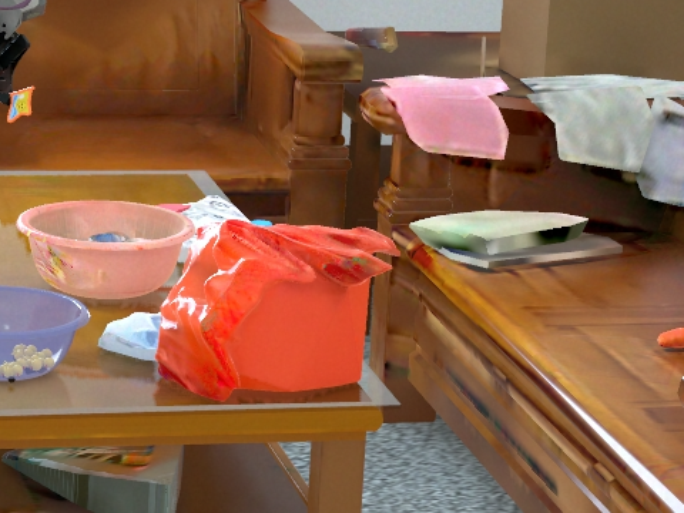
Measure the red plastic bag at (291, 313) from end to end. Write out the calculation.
Real size ≈ 27.3 cm
Edge pixels: (161, 306), (366, 318)
Size in the image = √((366 − 161)² + (318 − 306)²) = 205 px
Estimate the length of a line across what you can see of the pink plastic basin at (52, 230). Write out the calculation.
Real size ≈ 21.5 cm
Edge pixels: (31, 250), (180, 250)
Size in the image = 180 − 31 = 149 px
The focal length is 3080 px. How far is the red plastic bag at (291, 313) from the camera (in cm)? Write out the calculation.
Depth = focal length × real size ÷ size in the image = 3080 × 27.3 ÷ 205 = 410.2 cm
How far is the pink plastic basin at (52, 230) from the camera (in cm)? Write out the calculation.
Depth = focal length × real size ÷ size in the image = 3080 × 21.5 ÷ 149 = 444.4 cm
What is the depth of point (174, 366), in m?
4.04
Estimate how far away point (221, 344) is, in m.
3.97
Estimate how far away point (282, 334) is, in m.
4.00
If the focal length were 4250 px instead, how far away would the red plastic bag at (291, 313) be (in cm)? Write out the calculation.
Depth = focal length × real size ÷ size in the image = 4250 × 27.3 ÷ 205 = 566.0 cm
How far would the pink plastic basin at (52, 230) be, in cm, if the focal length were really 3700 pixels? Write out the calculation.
Depth = focal length × real size ÷ size in the image = 3700 × 21.5 ÷ 149 = 533.9 cm
